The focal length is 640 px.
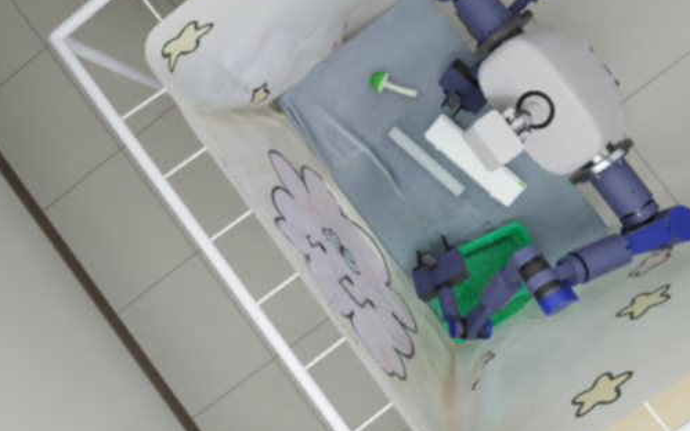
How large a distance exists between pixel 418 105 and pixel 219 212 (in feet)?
3.99

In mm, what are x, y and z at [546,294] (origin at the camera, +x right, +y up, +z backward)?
(410, -161, -1302)

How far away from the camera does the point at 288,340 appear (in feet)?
9.48

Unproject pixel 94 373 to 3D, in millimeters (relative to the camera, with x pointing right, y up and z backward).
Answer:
(-1003, -635, -2554)

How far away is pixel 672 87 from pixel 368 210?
1.51m

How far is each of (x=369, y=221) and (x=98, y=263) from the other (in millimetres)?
1530

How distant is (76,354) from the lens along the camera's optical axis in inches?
99.81

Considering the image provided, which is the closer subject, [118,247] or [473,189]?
[473,189]

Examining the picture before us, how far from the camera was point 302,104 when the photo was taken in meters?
2.11

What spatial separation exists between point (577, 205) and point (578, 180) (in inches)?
21.86

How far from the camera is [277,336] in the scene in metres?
1.09

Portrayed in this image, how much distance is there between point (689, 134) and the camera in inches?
105.63

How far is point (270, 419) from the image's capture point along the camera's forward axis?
9.535 ft

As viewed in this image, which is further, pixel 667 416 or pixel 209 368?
pixel 209 368

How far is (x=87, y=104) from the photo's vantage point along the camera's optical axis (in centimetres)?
297.0

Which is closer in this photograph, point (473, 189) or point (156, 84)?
point (156, 84)

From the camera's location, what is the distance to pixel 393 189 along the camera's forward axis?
2.08m

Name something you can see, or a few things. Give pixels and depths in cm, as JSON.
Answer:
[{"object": "plastic wrap roll", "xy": [429, 166], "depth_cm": 203.2}, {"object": "white wrap dispenser box", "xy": [451, 134], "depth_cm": 197.9}]
